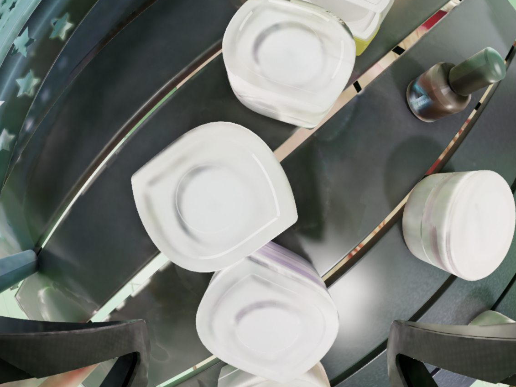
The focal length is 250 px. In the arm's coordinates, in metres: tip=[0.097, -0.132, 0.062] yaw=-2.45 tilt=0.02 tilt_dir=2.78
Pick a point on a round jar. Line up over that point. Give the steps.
Round jar: pixel (415, 203)
Going straight down, the gripper lands at: (265, 322)
Offset right in the image ≈ 0.073 m
Offset up in the image ≈ 0.041 m
Image right, in the arm's axes = (cos(yaw), sin(yaw)) = (cos(-2.45), sin(-2.45)) = (-0.770, -0.638)
Image up, in the arm's axes = (-sin(yaw), cos(yaw)) = (0.638, -0.770)
Move = offset right · image right + offset up · image up = 0.073 · (-0.770, -0.638) + 0.041 · (0.638, -0.770) = (-0.030, -0.078) m
Goal = tip + move = (0.097, -0.132) + (-0.030, -0.078) = (0.067, -0.210) m
Length of the move = √((-0.030)² + (-0.078)²) = 0.084 m
Lined up already (within 0.02 m)? 0.084 ≥ 0.02, so no
